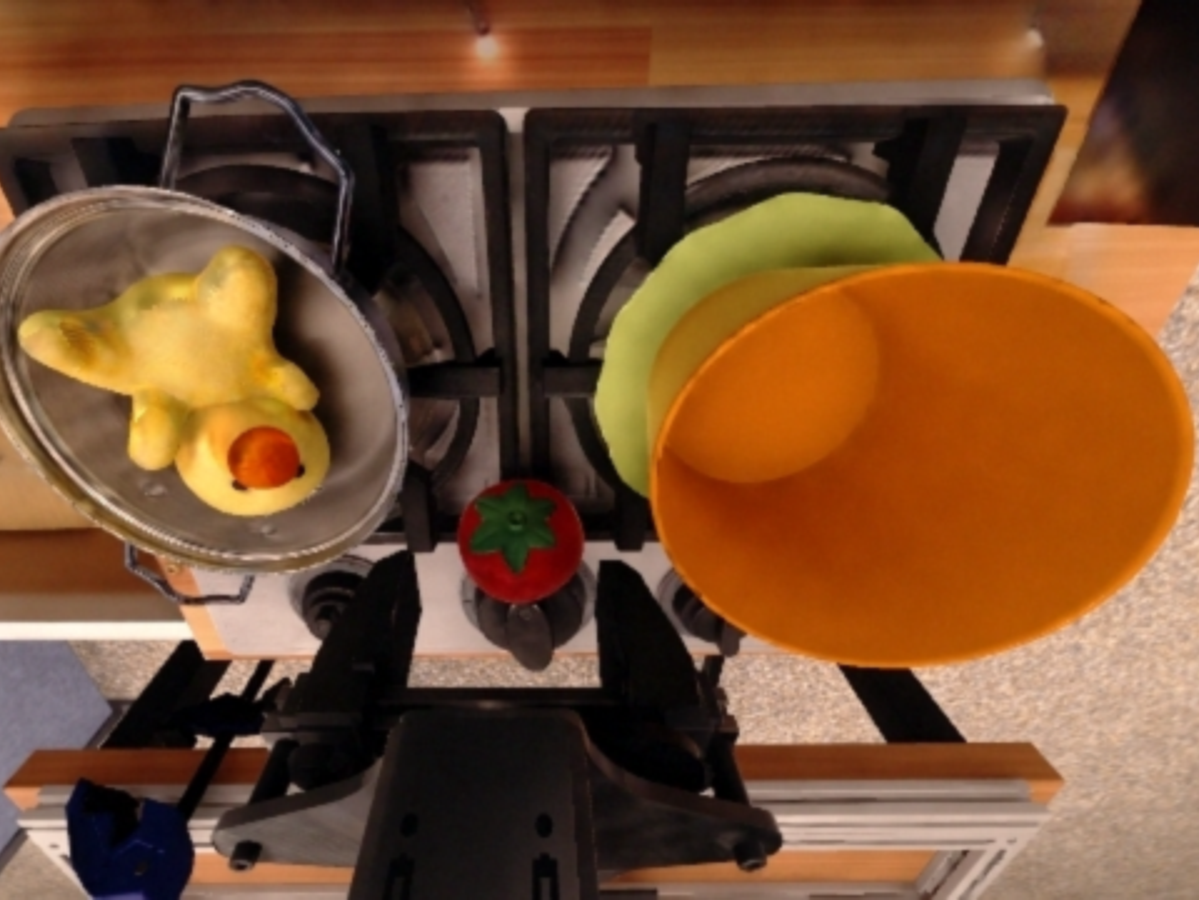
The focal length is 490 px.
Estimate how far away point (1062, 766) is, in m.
1.197
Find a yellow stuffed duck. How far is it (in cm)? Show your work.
Position in the image: (188, 378)
Edge pixels: (139, 282), (219, 509)
Size in the image = sqrt((219 - 139)^2 + (509 - 282)^2) = 241 px
Actual size: about 5.7 cm
Distance = focal length * actual size / size in the image = 490 * 5.7 / 241 = 11.6 cm
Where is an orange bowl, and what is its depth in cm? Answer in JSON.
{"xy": [775, 391], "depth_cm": 13.5}
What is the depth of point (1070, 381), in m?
0.087
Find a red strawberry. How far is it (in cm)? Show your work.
Position in the image: (528, 531)
Edge pixels: (457, 541), (583, 541)
Size in the image = 583 - 457 = 126 px
Actual size: about 3.9 cm
Distance = focal length * actual size / size in the image = 490 * 3.9 / 126 = 15.2 cm
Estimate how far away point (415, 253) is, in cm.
13.4
